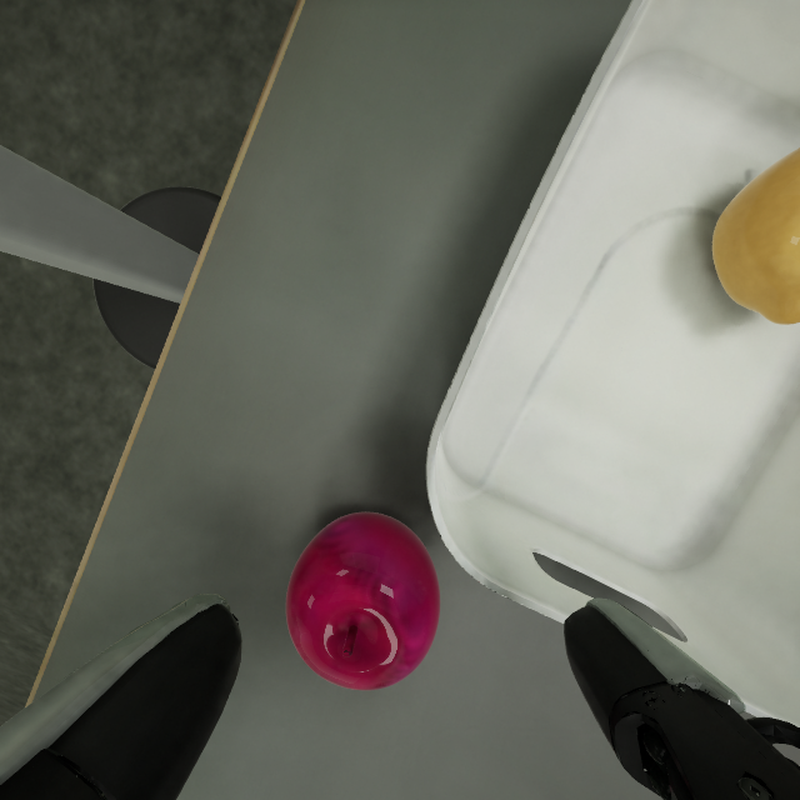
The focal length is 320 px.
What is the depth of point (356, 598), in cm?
14.1
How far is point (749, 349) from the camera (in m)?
0.189
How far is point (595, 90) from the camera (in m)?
0.098
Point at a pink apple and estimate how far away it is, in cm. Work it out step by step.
Position in the image: (373, 569)
Opposite edges: (286, 600), (439, 600)
Size in the image = 439 - 286 = 153 px
Real size: about 7.2 cm
Depth = focal length * real size / size in the image = 320 * 7.2 / 153 = 15.1 cm
